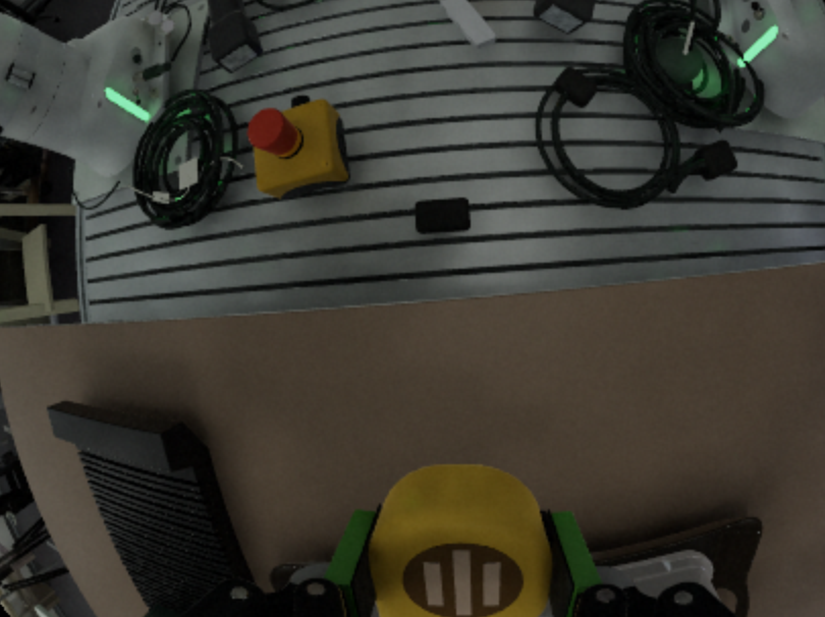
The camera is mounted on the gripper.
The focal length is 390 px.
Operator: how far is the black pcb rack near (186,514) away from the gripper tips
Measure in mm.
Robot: 267 mm
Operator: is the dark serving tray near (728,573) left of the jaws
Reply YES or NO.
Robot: NO
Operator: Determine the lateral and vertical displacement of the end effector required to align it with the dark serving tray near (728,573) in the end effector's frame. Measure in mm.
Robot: right by 229 mm and down by 175 mm
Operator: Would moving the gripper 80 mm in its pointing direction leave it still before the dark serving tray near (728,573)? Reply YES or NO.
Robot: YES
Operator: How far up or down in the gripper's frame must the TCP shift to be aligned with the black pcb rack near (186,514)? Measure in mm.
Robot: down by 103 mm
